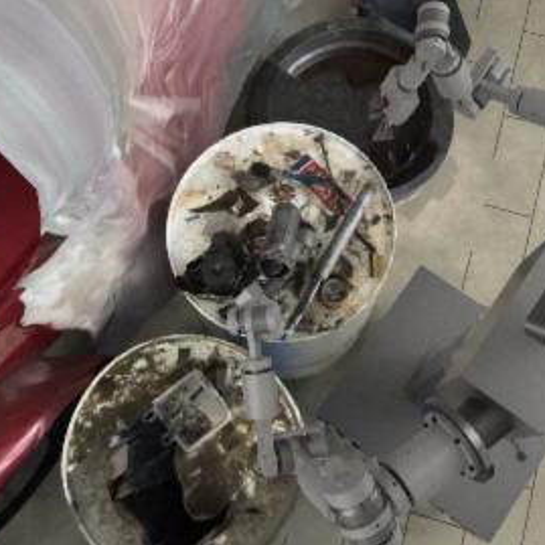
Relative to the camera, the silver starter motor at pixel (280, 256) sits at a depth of 1.93 m.
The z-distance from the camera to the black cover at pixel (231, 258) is 2.02 m.
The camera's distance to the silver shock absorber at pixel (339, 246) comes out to 2.05 m.
